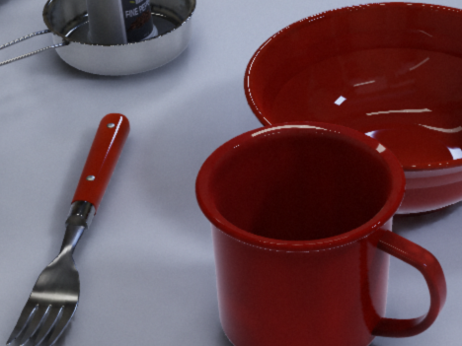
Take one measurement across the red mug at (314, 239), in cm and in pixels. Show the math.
Actual span ≈ 8.8 cm
Endpoints: (216, 276), (398, 208)
Apparent span = √((398 - 216)² + (276 - 208)²) = 194 px
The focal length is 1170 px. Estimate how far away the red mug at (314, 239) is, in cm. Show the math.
Distance from the camera = focal length · actual span / apparent span = 1170 · 8.8 / 194 = 53.1 cm
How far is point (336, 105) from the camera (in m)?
0.681
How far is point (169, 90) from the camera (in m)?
0.725
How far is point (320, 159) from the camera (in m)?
0.550
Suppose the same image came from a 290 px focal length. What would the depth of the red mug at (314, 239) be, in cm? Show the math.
Distance from the camera = focal length · actual span / apparent span = 290 · 8.8 / 194 = 13.2 cm
